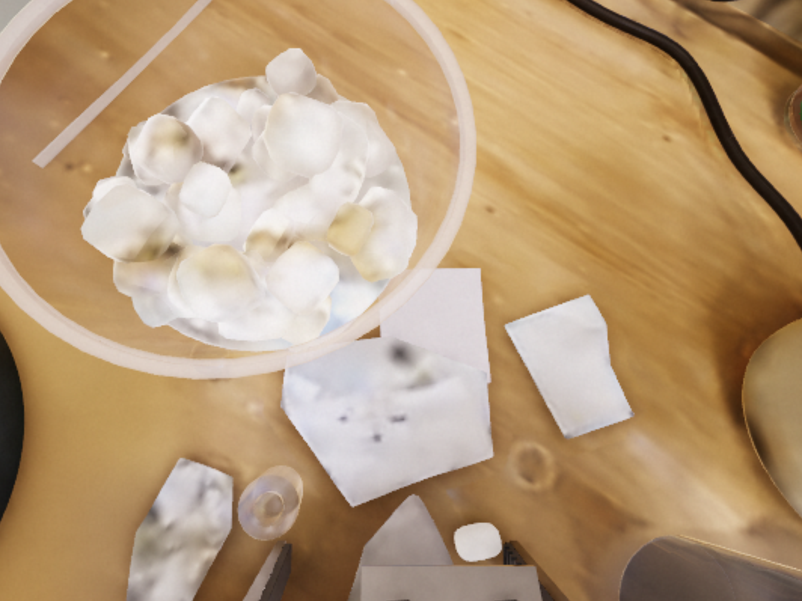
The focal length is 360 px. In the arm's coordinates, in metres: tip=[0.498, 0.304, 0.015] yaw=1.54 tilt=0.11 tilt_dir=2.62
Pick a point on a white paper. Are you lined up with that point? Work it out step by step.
White paper: at (567, 362)
Where the gripper would land: (395, 547)
Error right in the image ≈ 0.087 m
Error up in the image ≈ 0.085 m
Image right, in the arm's axes = (cos(yaw), sin(yaw)) = (cos(1.54), sin(1.54)) = (0.031, 1.000)
Image up, in the arm's axes = (-sin(yaw), cos(yaw)) = (-1.000, 0.031)
Move = error right × image right + error up × image up = 0.087 × (0.031, 1.000) + 0.085 × (-1.000, 0.031) = (-0.082, 0.090) m
Goal = tip + move = (0.498, 0.304) + (-0.082, 0.090) = (0.416, 0.394) m
Length of the move = √((-0.082)² + 0.090²) = 0.122 m
Lined up (within 0.02 m)? 0.122 ≥ 0.02, so no
